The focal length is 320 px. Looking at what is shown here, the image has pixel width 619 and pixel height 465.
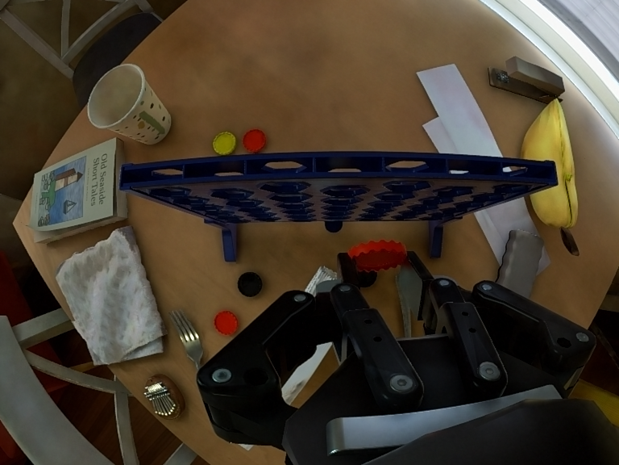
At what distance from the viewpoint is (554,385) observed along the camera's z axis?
0.212 feet

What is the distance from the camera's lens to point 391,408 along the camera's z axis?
0.065 metres

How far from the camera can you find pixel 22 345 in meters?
0.338

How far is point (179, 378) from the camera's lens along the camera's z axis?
1.272 ft

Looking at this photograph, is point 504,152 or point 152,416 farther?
point 152,416

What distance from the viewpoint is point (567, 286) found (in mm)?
372

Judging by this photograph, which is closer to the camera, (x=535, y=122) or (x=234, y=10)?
(x=535, y=122)

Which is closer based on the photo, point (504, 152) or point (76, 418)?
point (504, 152)

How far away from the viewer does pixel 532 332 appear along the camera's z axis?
0.094 meters

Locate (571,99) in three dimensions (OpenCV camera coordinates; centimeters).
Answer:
(46.7, -23.7, 39.4)

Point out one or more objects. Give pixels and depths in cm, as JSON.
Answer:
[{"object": "white paper", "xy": [481, 140], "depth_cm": 39.3}, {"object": "white cloth", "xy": [102, 276], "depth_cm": 37.2}, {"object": "paperback book", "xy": [59, 212], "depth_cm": 37.7}]

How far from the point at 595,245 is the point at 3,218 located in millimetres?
1807

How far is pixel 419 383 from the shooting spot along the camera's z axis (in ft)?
0.223

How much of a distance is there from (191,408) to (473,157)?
1.485ft

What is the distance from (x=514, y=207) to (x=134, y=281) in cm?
53.3

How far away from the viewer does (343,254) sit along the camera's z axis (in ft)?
0.534

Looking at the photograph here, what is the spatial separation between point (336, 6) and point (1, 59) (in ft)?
3.639

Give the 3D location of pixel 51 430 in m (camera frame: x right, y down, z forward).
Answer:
(-0.368, 0.282, 0.280)
